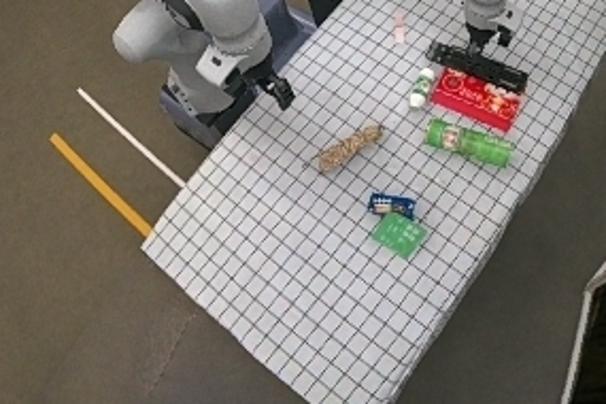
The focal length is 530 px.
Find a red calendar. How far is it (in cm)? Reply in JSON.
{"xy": [483, 105], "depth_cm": 128.2}
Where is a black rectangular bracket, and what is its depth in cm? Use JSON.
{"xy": [507, 79], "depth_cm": 128.6}
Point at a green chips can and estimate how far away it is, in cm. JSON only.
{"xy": [436, 130], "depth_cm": 120.6}
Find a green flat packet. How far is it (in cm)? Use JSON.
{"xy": [398, 237], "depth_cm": 116.8}
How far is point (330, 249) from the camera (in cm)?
118.3
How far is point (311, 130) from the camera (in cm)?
130.7
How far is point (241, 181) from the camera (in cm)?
126.9
